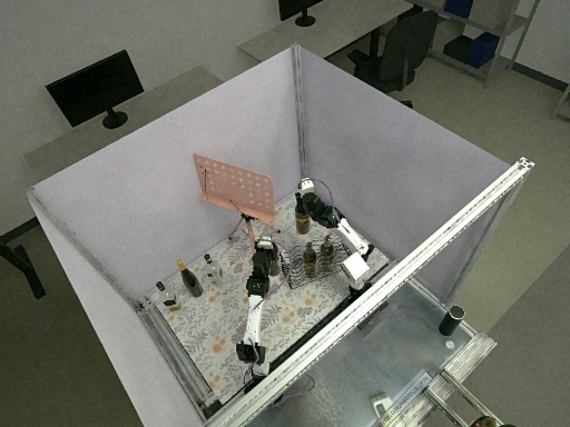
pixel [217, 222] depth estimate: 2.19 m.
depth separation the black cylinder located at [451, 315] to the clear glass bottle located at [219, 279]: 0.35 m.
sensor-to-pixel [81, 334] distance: 2.86 m.
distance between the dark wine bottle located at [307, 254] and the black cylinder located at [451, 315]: 0.70 m.
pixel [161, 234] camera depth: 1.95 m.
